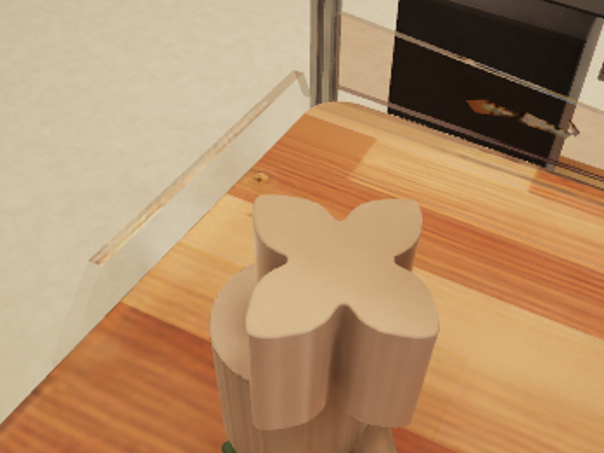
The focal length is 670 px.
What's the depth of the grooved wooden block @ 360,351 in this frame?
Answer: 90 millimeters
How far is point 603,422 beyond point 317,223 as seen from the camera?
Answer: 101 millimeters
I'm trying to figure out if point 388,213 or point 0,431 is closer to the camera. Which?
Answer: point 388,213
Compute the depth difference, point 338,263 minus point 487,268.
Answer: -149 millimeters
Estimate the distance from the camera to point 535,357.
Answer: 213 millimeters
